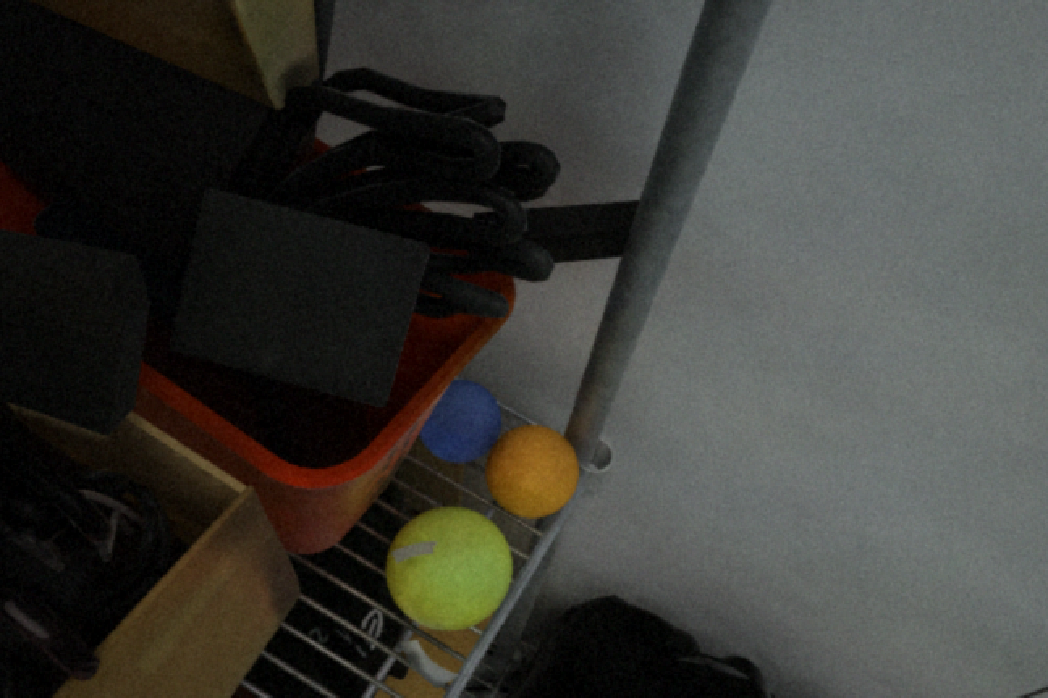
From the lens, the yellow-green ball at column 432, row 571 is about twenty-one inches away.
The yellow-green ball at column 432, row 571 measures three inches across.
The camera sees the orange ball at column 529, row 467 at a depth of twenty-three inches.
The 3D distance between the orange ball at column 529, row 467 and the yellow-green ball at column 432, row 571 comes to four inches.
